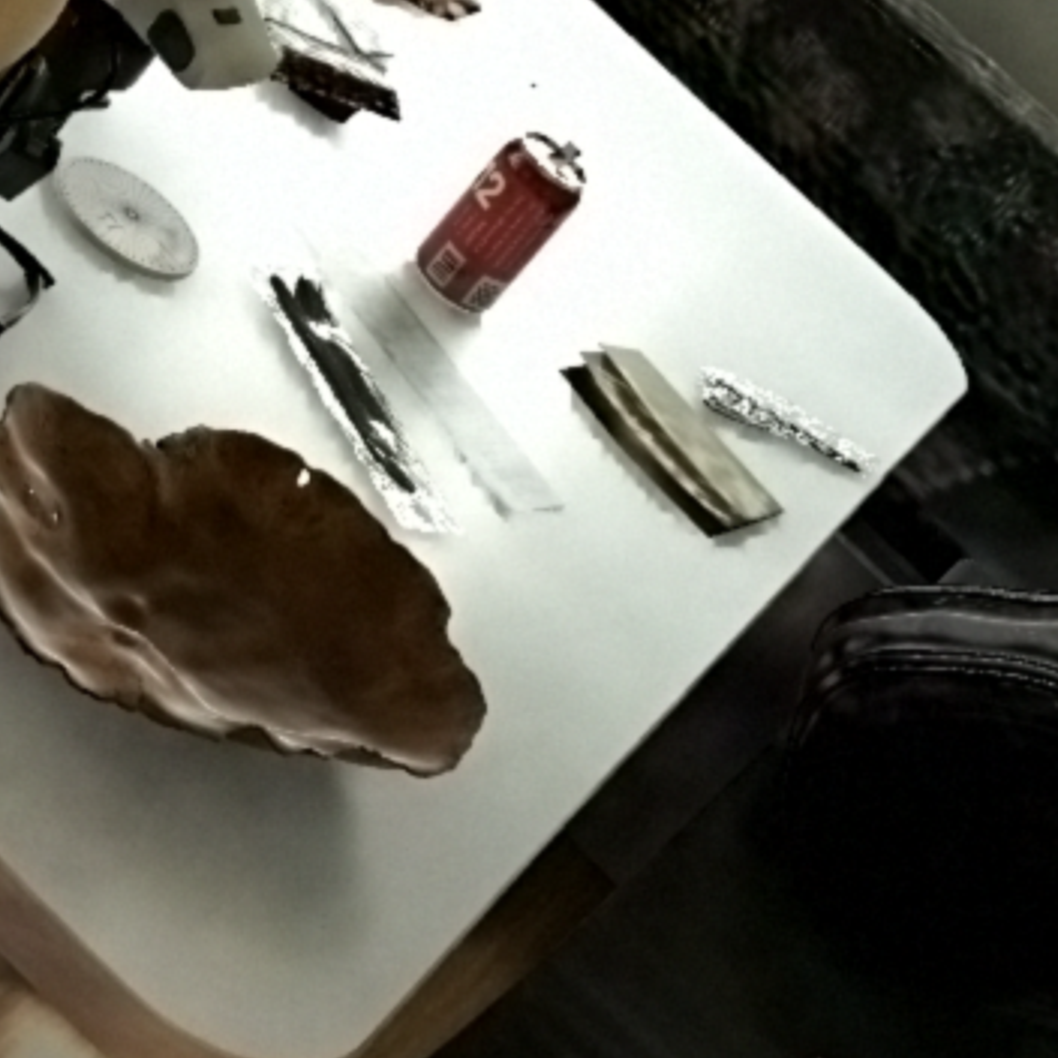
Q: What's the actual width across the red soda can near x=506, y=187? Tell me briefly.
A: Something like 0.07 m.
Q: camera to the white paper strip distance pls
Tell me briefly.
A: I'd say 1.98 m.
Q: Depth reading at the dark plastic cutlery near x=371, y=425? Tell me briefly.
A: Approximately 1.84 m.
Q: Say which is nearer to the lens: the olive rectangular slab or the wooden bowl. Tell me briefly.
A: the wooden bowl
